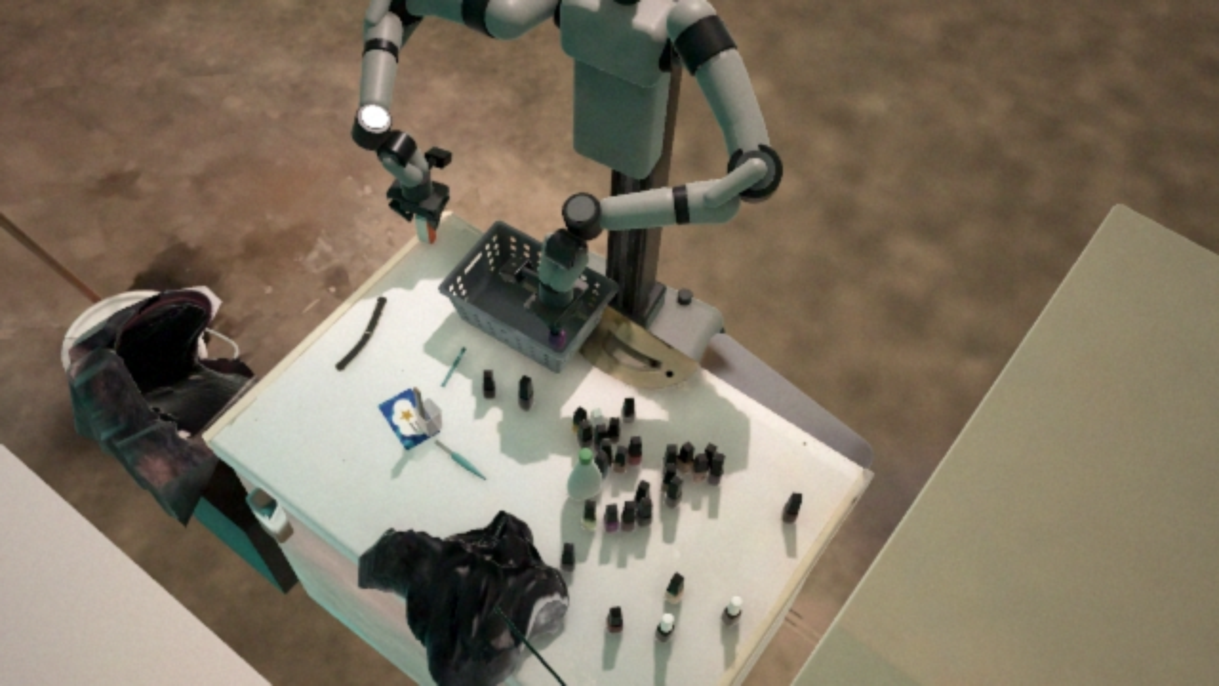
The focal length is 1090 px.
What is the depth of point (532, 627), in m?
1.720
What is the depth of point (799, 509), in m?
1.826
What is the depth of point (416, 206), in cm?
202.1
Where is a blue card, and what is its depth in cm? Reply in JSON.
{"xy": [410, 431], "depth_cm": 193.6}
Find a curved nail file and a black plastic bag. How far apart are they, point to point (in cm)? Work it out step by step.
Curved nail file: at (362, 342), depth ≈ 202.8 cm
Black plastic bag: at (477, 645), depth ≈ 167.2 cm
Offset in the image plane ≈ 53.0 cm
Depth offset = 202.8 − 167.2 = 35.6 cm
Total distance = √(offset in the image plane² + depth offset²) = √(53.0² + 35.6²) = 63.8 cm
